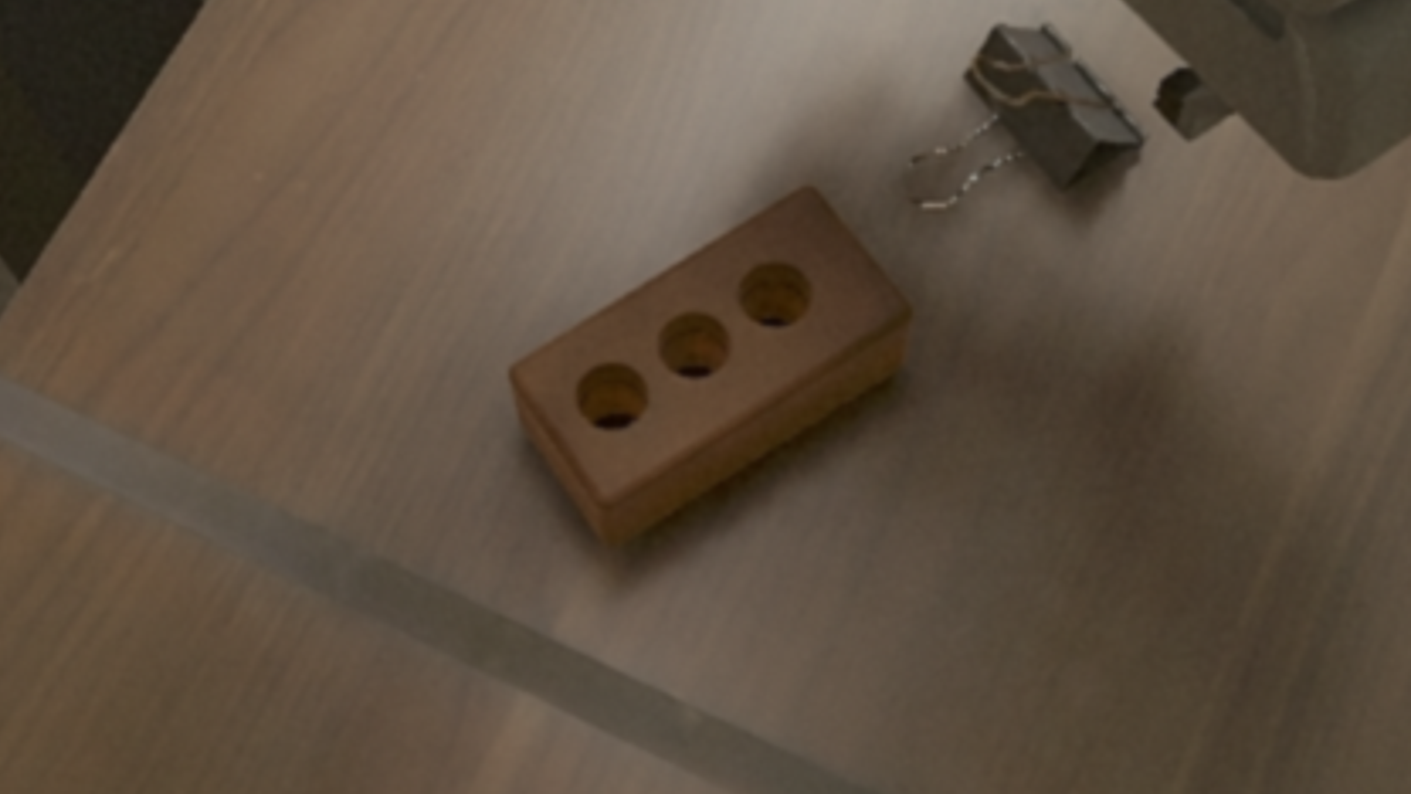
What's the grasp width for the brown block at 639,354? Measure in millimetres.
roughly 62mm
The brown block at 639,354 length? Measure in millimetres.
Roughly 113mm at its longest.
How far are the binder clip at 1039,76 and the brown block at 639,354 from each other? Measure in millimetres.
About 158mm.
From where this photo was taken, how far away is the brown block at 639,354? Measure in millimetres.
Around 591mm.
